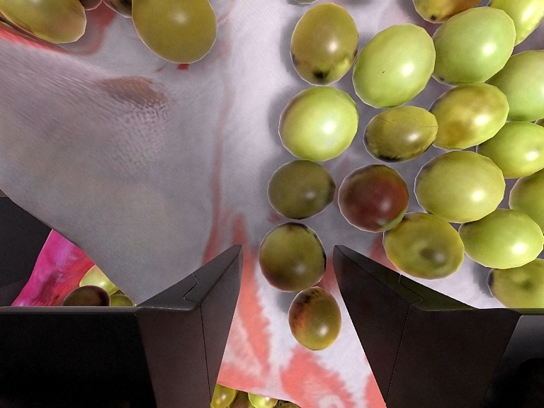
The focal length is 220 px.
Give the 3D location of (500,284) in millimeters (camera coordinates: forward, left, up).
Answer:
(115, -118, -41)

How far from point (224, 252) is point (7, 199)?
1.441ft

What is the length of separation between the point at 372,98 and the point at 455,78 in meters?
0.041

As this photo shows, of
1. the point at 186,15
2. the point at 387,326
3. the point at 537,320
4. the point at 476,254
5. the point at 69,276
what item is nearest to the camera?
the point at 537,320

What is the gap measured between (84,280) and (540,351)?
0.250 metres

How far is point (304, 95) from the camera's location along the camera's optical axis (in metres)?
0.093

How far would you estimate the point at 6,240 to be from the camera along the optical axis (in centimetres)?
28.0

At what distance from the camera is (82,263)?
0.574 ft

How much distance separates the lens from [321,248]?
0.328 feet

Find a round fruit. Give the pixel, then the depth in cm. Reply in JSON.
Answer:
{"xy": [290, 244], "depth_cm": 9.4}

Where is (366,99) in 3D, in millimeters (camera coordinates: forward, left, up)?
(108, -45, 50)

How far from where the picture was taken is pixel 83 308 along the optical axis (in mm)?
35

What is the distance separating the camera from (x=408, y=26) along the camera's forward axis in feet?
0.298

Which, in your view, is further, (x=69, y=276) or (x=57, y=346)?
(x=69, y=276)

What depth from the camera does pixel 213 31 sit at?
3.85 inches

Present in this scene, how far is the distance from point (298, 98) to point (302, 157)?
2.5 cm

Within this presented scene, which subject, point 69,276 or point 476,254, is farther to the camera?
point 69,276

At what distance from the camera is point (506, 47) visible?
0.093 meters
